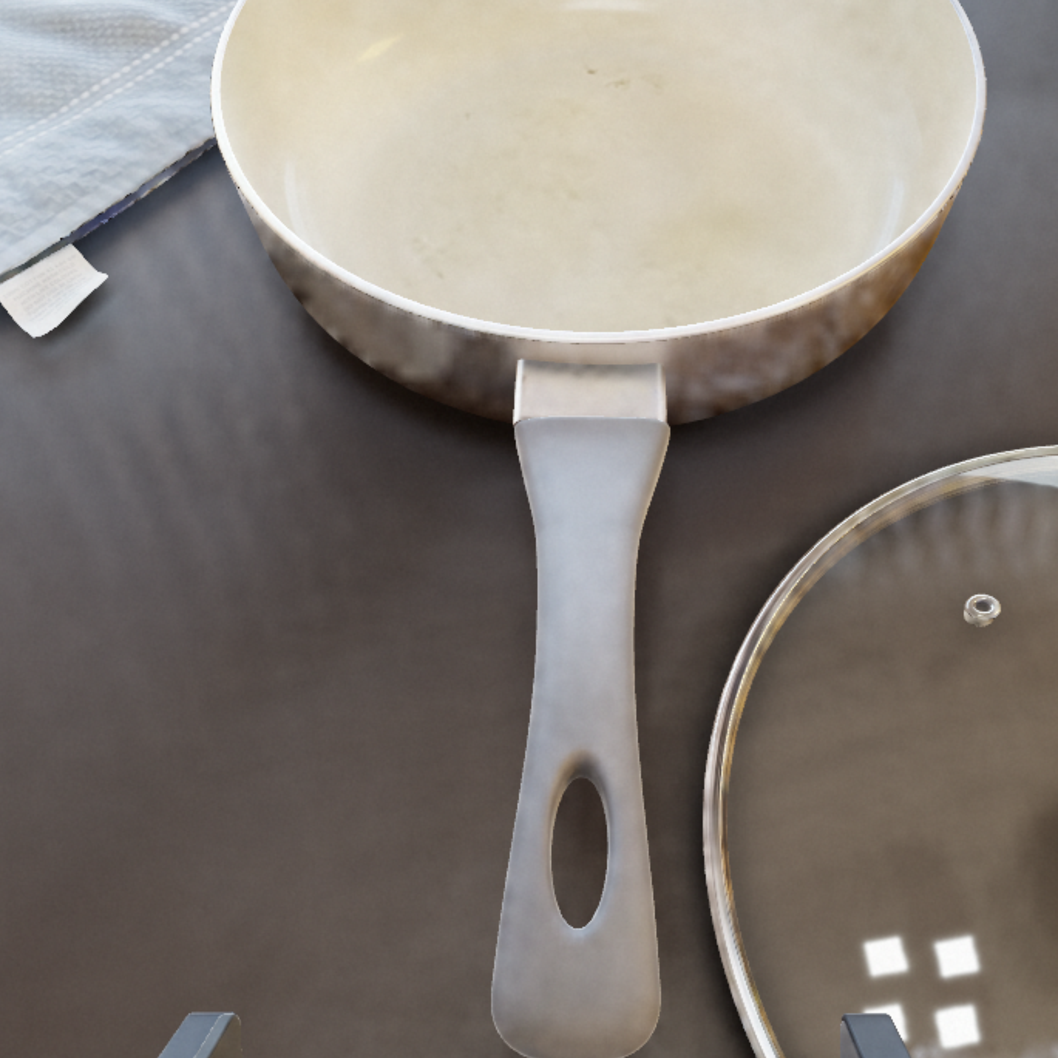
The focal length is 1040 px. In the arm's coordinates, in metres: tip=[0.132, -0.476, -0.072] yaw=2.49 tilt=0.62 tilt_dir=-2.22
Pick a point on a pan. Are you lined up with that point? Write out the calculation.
Pan: pixel (800, 176)
Going straight down, the gripper lands at: (550, 1040)
Gap right in the picture ~ 0.093 m
Gap up in the picture ~ 0.330 m
Picture right, in the arm's axes = (cos(yaw), sin(yaw)) = (cos(2.49), sin(2.49)) = (-0.795, 0.606)
Picture up, in the arm's axes = (-sin(yaw), cos(yaw)) = (-0.606, -0.795)
Move = gap right * picture right + gap up * picture up = 0.093 * (-0.795, 0.606) + 0.330 * (-0.606, -0.795) = (-0.274, -0.206) m
Target = tip + move = (0.132, -0.476) + (-0.274, -0.206) = (-0.142, -0.682) m
Distance to move = sqrt((-0.274)**2 + (-0.206)**2) = 0.343 m
Lined up (within 0.02 m)? 0.343 >= 0.02, so no
